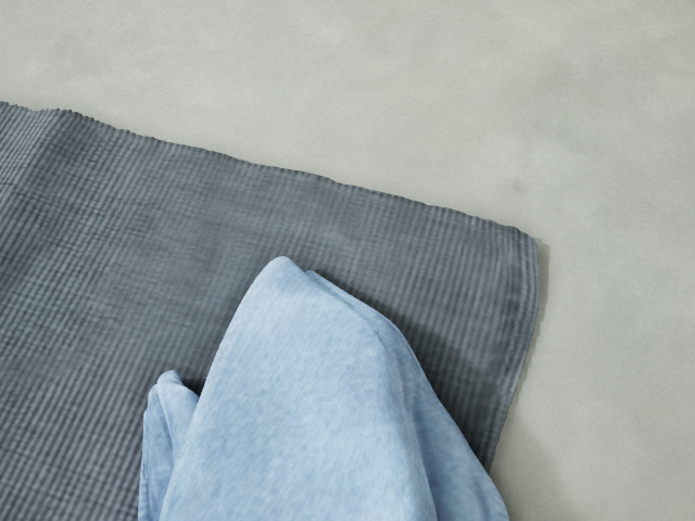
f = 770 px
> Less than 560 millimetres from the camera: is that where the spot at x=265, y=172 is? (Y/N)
Y
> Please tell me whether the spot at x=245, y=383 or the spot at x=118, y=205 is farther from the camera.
the spot at x=118, y=205
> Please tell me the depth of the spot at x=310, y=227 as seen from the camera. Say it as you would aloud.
three hundred five millimetres
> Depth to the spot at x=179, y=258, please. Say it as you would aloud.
two hundred ninety-eight millimetres
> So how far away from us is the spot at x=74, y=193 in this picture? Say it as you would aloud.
three hundred fifteen millimetres
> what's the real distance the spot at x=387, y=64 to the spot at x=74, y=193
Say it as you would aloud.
one hundred fifty-one millimetres
